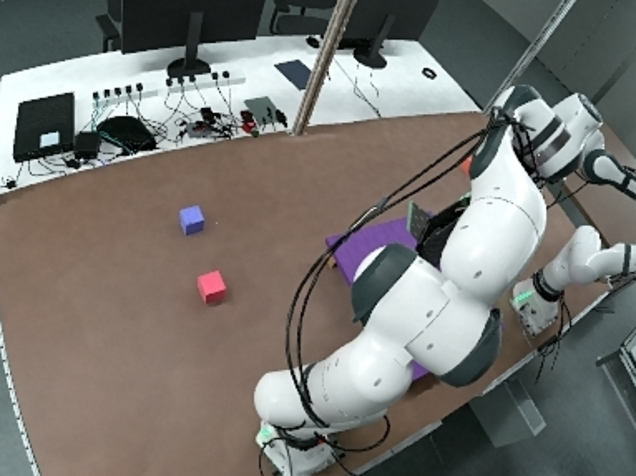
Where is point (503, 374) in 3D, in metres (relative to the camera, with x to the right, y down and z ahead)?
(0.638, 0.468, 1.302)

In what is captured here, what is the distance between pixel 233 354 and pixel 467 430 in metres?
1.444

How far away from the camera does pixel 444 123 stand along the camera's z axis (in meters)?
2.010

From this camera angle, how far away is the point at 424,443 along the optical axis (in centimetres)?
181.9

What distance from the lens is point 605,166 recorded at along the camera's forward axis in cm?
95.8

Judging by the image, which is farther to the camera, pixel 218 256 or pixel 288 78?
pixel 288 78

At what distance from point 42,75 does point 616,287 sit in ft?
9.258

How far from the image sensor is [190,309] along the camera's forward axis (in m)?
1.139

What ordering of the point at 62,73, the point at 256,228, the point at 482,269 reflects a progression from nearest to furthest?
the point at 482,269
the point at 256,228
the point at 62,73

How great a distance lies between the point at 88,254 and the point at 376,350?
3.250ft

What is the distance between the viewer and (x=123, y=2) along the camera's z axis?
129.1 centimetres

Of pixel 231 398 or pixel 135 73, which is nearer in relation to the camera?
pixel 231 398

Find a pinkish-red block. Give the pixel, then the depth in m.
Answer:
[213, 287], 1.131 m

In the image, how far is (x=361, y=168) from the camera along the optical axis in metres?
1.644

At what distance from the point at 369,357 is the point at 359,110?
1561mm

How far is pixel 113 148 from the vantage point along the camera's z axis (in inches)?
54.38

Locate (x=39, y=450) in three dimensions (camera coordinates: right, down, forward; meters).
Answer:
(-0.714, 0.510, 0.804)

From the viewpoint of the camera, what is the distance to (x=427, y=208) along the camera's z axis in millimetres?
1625
